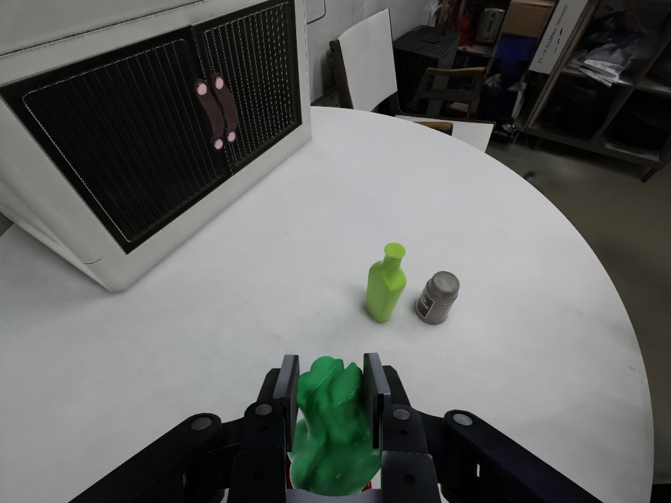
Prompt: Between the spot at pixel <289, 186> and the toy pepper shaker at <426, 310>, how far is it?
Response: 327 mm

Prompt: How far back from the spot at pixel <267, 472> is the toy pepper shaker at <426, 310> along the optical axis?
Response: 307 mm

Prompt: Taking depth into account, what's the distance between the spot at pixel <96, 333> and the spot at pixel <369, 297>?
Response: 337 mm

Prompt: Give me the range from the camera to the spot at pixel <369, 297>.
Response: 382 mm

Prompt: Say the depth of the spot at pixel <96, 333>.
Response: 375 mm

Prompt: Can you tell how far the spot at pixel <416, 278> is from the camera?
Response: 440 mm

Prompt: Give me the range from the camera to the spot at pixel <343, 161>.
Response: 614 mm

